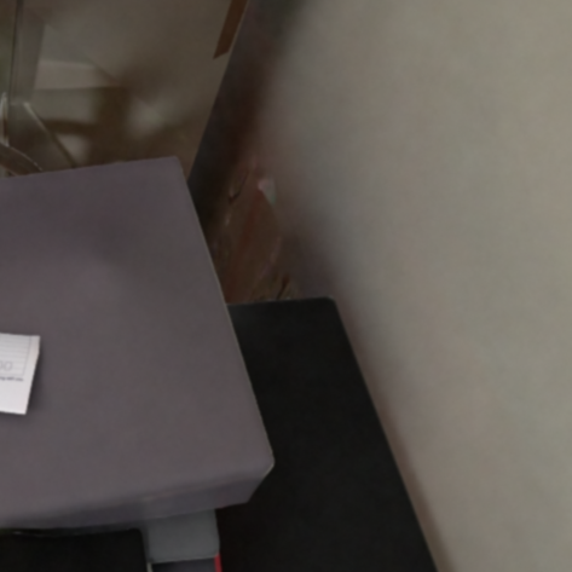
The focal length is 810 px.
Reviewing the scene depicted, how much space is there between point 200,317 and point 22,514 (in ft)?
0.593

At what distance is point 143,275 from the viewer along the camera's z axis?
58.5 centimetres

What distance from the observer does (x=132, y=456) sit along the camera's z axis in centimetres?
53.7

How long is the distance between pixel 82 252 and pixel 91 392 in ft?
0.331

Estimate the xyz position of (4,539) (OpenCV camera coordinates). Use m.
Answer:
(-0.193, 0.171, 0.561)

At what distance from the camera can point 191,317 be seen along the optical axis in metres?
0.598

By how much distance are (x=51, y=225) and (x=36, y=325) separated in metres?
0.092

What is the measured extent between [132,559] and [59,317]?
18.3 cm

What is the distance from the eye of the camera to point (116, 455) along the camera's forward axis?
1.750 ft

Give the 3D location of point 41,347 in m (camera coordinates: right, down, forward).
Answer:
(-0.162, 0.041, 0.530)

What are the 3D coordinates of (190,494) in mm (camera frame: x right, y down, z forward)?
(-66, 138, 565)

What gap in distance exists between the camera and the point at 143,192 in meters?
0.659

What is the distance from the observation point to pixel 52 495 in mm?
512

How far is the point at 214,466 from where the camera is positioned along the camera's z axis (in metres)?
0.555

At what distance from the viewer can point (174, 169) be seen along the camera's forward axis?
2.255ft

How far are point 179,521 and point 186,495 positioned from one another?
0.074m

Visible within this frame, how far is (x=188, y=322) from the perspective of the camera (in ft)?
1.947
